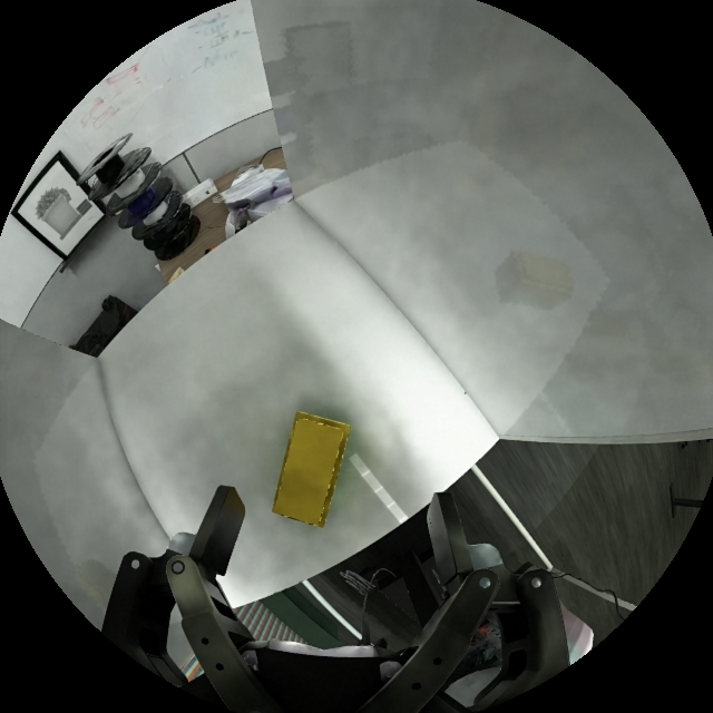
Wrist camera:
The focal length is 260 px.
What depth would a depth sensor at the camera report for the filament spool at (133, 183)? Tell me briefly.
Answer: The depth is 15.0 inches.
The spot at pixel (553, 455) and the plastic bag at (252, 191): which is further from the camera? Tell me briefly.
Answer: The spot at pixel (553, 455) is farther.
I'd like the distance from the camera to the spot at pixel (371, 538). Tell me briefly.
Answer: The spot at pixel (371, 538) sits about 6.2 inches away.
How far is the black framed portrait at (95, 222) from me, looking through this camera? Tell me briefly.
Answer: 18.6 inches from the camera.
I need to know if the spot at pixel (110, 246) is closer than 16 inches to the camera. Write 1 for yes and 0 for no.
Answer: 0
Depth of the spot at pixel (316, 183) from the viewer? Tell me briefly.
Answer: Estimated at 6.6 inches.
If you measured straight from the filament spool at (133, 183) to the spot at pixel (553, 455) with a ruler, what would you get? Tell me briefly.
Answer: ~87.4 inches
